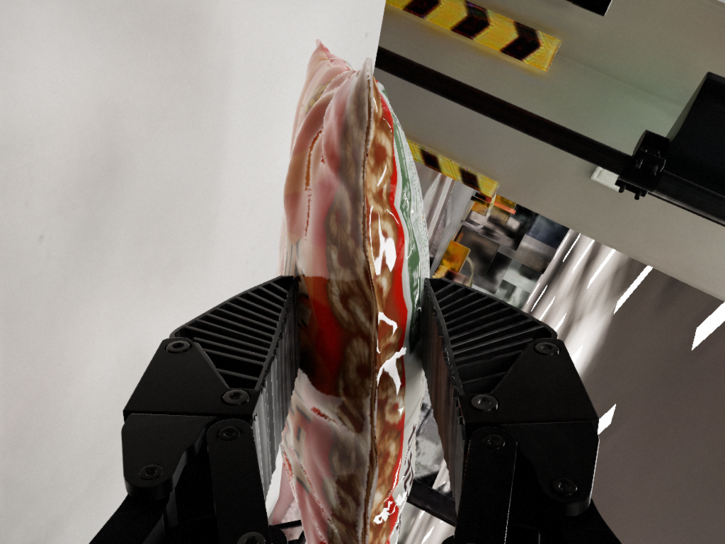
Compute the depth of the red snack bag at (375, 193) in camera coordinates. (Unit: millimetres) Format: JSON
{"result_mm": 146}
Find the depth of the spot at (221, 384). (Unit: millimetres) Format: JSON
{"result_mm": 134}
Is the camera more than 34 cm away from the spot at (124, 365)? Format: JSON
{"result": true}
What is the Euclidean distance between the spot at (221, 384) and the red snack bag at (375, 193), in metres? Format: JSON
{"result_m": 0.051}
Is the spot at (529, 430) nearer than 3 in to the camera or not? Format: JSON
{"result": false}
